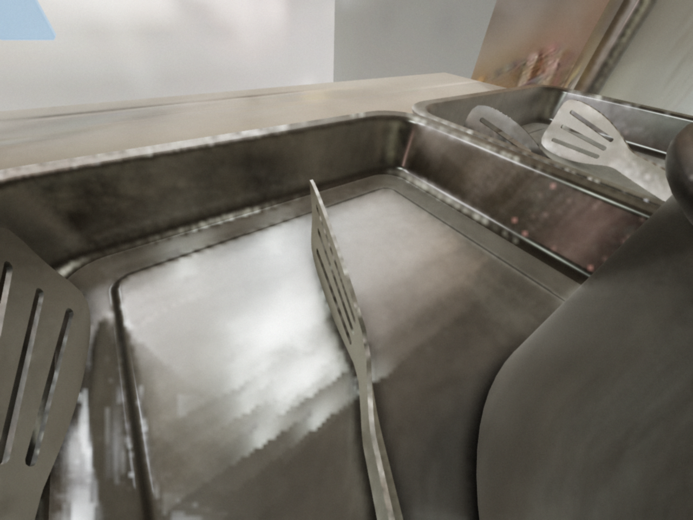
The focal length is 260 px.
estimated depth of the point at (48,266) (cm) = 10.2
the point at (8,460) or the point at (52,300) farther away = point at (52,300)
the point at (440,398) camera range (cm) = 9.8
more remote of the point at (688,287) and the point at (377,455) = point at (377,455)
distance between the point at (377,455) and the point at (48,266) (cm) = 13.7
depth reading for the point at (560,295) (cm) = 14.1
